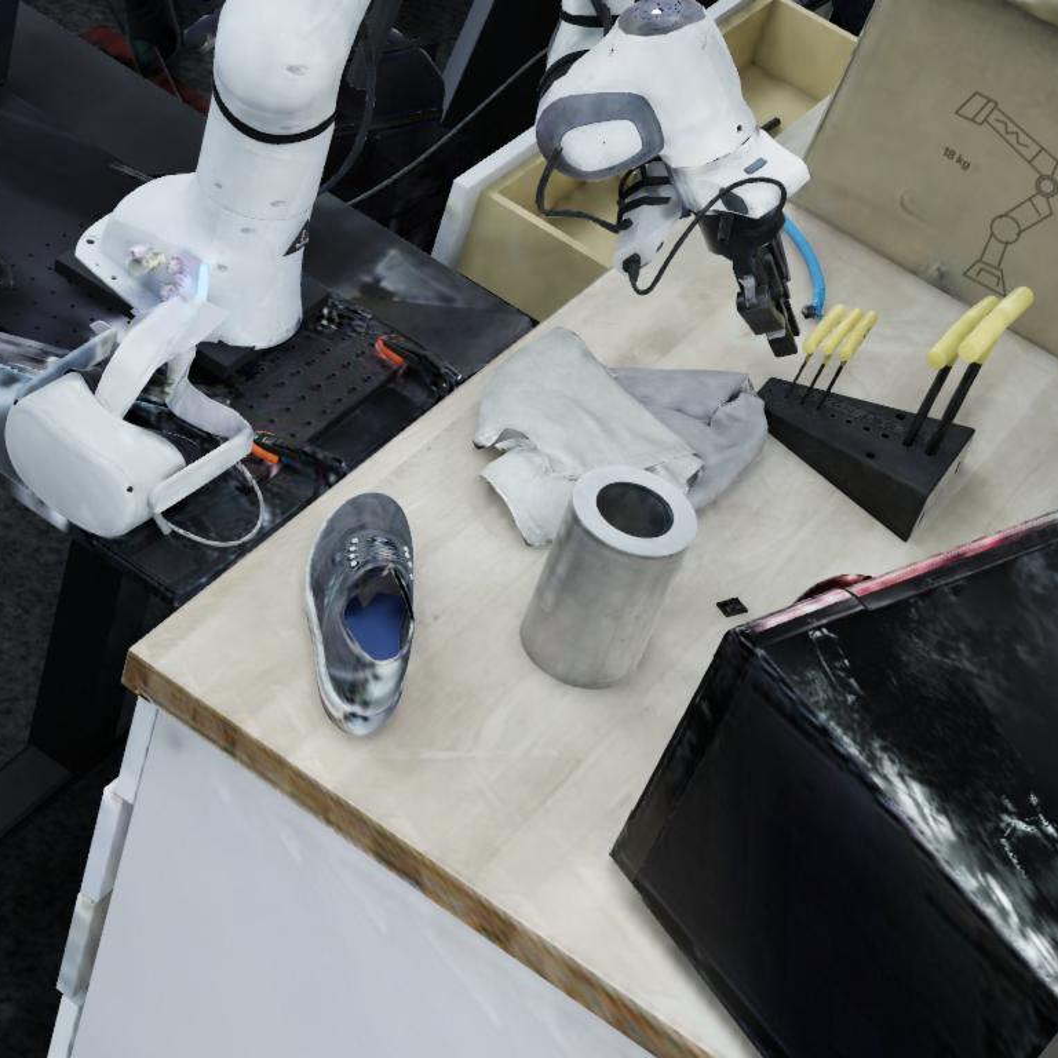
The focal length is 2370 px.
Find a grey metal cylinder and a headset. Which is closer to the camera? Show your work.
Grey metal cylinder: pixel (604, 539), depth: about 180.0 cm
Headset: pixel (137, 464), depth: about 200.5 cm
Compare the depths: 180.0 < 200.5
Closer: grey metal cylinder
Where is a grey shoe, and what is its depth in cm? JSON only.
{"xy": [350, 667], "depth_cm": 177.0}
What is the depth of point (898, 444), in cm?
218.0
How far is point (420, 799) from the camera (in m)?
1.770
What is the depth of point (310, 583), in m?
1.880
